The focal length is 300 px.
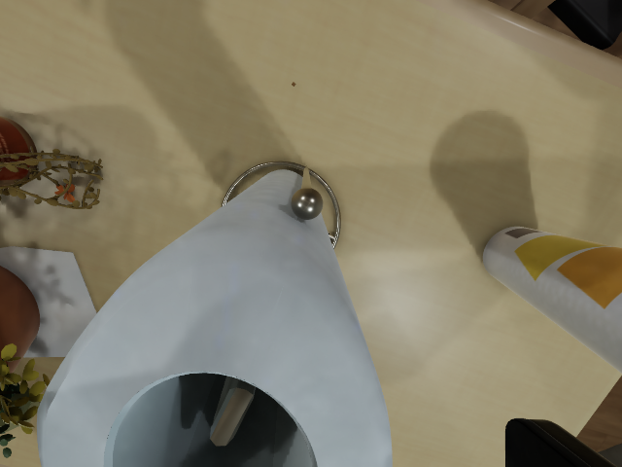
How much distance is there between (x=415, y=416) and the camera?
40.0 centimetres

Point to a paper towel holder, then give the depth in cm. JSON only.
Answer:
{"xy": [305, 202], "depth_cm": 8.8}

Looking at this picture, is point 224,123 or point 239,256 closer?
point 239,256

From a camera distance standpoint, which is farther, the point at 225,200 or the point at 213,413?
the point at 225,200

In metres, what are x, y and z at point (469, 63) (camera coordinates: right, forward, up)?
(0.155, 0.301, 0.166)

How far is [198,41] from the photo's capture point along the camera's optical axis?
28.9 cm

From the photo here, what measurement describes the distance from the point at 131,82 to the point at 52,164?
126 mm

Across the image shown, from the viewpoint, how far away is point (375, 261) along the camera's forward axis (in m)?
0.35

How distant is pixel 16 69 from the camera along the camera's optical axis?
0.29 metres

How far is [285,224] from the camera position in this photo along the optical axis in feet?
0.26

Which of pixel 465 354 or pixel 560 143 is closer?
pixel 560 143

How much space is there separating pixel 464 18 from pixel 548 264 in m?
0.24

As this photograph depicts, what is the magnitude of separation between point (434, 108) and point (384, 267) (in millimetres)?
175

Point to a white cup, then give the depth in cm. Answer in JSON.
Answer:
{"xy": [607, 299], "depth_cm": 20.3}

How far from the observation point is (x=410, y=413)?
1.307 feet

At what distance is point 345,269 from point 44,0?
402mm

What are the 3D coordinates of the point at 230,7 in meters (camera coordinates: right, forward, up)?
(-0.077, 0.283, 0.215)

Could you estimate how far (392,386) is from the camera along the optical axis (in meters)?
0.39

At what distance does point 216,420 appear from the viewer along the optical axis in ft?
0.20
